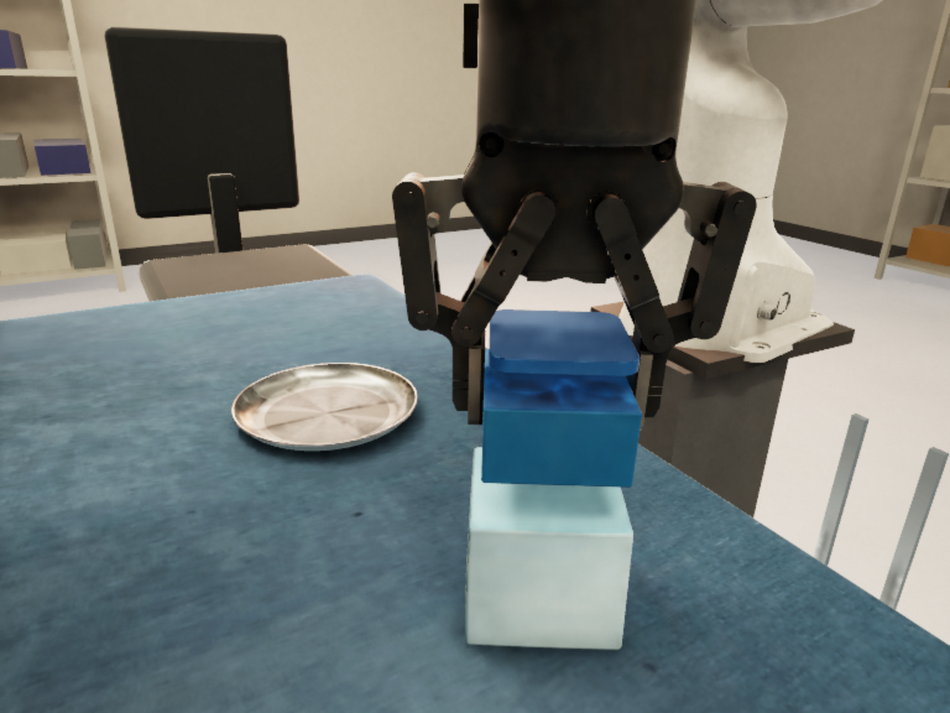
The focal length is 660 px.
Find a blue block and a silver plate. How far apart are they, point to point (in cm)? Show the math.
Blue block: at (569, 436), depth ≈ 26.5 cm
Silver plate: at (295, 417), depth ≈ 50.3 cm
Offset in the image plane ≈ 17.4 cm
Depth offset = 50.3 - 26.5 = 23.8 cm
Straight-line distance = sqrt(offset in the image plane^2 + depth offset^2) = sqrt(17.4^2 + 23.8^2) = 29.5 cm
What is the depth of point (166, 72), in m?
1.517
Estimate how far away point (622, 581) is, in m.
0.289
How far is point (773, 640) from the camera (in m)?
0.313
